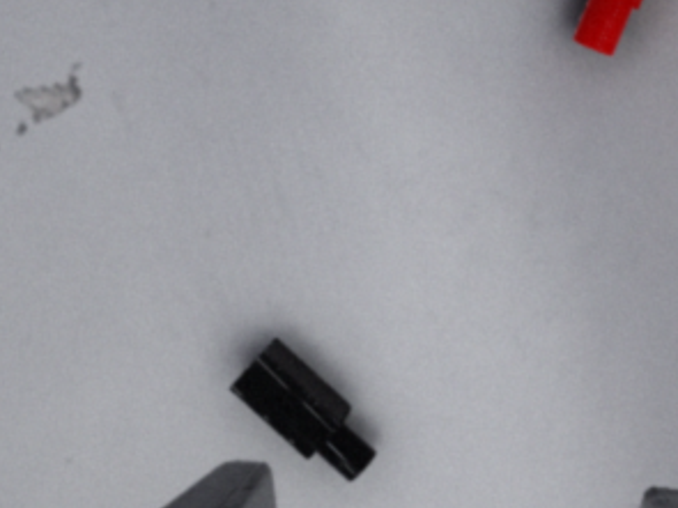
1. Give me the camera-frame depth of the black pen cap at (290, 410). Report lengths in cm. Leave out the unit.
29.0
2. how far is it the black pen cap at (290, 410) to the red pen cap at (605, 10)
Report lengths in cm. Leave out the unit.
10.7
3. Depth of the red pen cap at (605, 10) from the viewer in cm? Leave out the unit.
26.3
